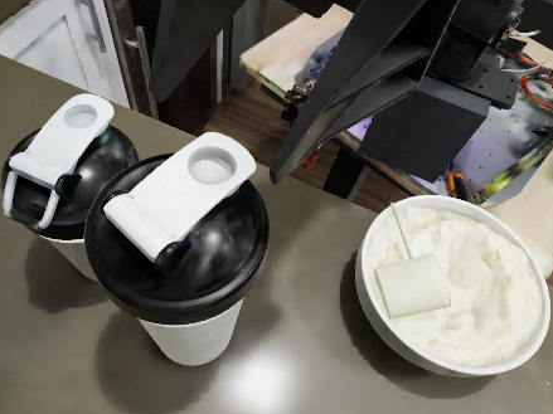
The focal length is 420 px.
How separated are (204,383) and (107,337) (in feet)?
0.316

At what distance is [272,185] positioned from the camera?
475 mm

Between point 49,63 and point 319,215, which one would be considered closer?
point 319,215

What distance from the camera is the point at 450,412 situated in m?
0.376

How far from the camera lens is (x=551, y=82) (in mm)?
889

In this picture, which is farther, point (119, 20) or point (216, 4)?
point (119, 20)

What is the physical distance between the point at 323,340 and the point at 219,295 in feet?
0.735

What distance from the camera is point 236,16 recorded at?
4.818 feet

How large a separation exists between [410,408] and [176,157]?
0.313 m

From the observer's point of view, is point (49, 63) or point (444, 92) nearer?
point (444, 92)

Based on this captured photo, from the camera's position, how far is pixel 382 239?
1.316ft

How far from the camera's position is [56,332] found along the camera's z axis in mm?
364

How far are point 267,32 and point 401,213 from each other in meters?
1.539

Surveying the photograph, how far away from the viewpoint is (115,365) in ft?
1.172

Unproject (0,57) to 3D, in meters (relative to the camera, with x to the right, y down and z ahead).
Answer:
(-0.359, -0.195, 0.524)

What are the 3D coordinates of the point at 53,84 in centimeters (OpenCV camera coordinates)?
(-28.2, -15.4, 51.1)

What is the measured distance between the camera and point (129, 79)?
3.399 ft
